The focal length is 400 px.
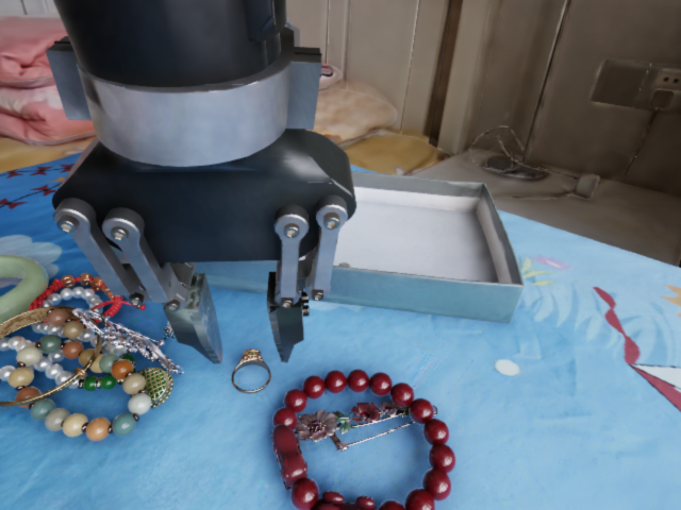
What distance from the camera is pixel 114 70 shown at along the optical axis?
8.4 centimetres

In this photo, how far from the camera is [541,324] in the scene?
0.907 ft

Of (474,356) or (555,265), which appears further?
(555,265)

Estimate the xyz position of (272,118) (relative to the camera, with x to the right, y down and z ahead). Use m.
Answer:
(-0.017, -0.034, 0.100)

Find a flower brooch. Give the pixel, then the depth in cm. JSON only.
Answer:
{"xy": [321, 422], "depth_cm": 19.7}

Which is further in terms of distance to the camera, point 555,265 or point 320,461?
point 555,265

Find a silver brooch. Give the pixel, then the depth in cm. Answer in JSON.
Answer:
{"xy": [122, 346], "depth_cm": 22.3}

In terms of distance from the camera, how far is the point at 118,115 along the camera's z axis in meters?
0.089

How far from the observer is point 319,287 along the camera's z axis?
0.148 meters

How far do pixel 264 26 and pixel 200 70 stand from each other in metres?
0.017

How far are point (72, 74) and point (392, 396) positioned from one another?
18.2 cm

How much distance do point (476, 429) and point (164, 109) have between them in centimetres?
20.2

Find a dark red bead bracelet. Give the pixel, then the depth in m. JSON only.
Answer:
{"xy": [297, 397], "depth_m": 0.202}

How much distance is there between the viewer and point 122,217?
119 mm

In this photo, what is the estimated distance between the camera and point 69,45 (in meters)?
0.101

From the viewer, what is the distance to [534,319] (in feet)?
0.922

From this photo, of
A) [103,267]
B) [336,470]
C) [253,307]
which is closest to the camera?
[103,267]

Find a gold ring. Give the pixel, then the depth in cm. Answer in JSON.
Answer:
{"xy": [247, 355], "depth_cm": 23.2}

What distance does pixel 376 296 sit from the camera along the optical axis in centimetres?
27.7

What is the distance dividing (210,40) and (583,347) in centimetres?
27.6

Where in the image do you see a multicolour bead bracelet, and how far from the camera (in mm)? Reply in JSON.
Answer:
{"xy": [46, 411], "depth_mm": 196}

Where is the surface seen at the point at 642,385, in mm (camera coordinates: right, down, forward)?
(177, 77, 235)
